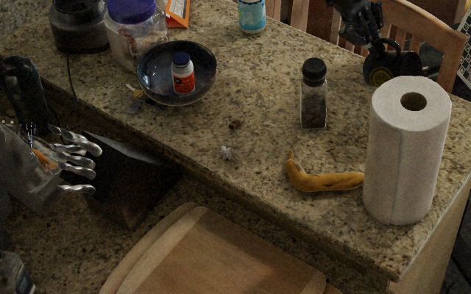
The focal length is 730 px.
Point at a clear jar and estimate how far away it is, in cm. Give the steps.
Pixel: (129, 45)
Edges: (109, 44), (168, 34)
Span in the image = √((168 - 109)² + (44 - 34)²) = 60 px
True span ≈ 14.5 cm
Depth = focal length × true span / span in the image = 730 × 14.5 / 60 = 176.4 cm
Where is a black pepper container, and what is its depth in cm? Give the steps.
Pixel: (317, 107)
Edges: (300, 102), (327, 103)
Span in the image = √((327 - 300)² + (103 - 102)²) = 27 px
True span ≈ 5.8 cm
Depth = focal length × true span / span in the image = 730 × 5.8 / 27 = 156.8 cm
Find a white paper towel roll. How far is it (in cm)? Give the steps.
Pixel: (418, 126)
Edges: (367, 147), (442, 154)
Span in the image = √((442 - 367)² + (154 - 147)²) = 75 px
True span ≈ 13.5 cm
Depth = focal length × true span / span in the image = 730 × 13.5 / 75 = 131.4 cm
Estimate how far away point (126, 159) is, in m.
1.481
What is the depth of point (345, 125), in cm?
163.4
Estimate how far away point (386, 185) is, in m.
1.363
